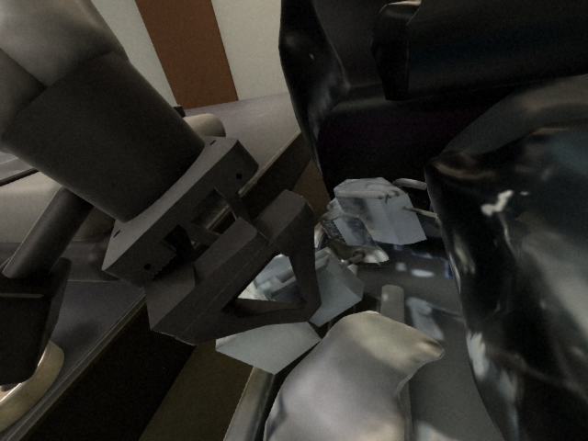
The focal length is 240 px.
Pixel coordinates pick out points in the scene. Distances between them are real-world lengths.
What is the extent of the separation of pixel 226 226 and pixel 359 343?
1.588ft

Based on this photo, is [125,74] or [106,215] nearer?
[125,74]

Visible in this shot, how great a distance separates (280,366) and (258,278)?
0.054 meters

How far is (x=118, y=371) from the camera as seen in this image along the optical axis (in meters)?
0.336

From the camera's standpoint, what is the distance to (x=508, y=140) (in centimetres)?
16.1

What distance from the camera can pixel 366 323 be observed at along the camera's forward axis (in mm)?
141

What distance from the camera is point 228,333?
9.5 centimetres

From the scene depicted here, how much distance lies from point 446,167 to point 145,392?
0.508m

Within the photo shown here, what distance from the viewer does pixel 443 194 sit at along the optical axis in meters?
0.179

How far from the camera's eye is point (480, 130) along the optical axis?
0.643 feet

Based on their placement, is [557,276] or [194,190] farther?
[557,276]

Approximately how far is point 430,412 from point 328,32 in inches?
11.33

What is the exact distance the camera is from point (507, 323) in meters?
0.123

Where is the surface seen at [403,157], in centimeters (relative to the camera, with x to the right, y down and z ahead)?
(11.7, -6.7, 25.4)

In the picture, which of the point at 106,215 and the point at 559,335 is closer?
the point at 559,335

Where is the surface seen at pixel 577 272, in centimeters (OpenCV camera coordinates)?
(12.5, 2.3, 10.5)

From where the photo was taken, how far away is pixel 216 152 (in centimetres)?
9.4
